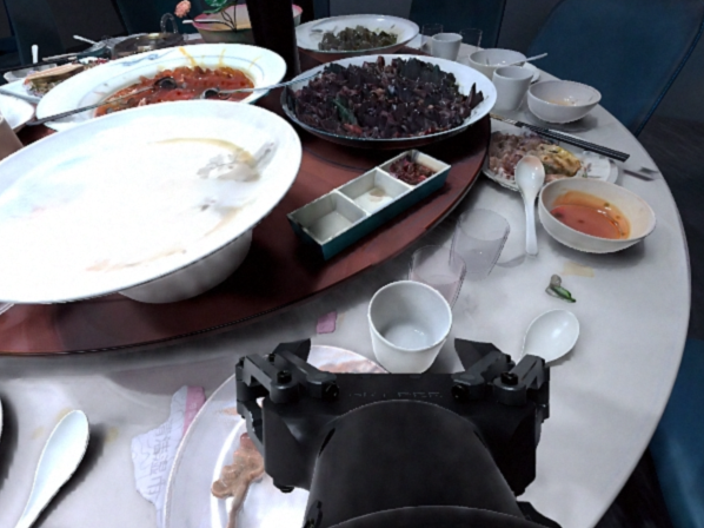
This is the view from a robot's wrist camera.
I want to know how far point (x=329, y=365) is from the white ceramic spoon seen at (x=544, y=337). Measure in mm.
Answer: 219
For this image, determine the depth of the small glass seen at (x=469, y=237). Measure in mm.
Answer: 353
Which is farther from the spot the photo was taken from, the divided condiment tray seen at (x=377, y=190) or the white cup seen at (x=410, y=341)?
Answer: divided condiment tray
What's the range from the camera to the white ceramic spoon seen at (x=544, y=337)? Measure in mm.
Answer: 341
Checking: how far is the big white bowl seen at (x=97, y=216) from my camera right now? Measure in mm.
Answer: 300
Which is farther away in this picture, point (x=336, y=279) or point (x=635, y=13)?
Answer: point (x=635, y=13)
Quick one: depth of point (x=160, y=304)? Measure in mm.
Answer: 335
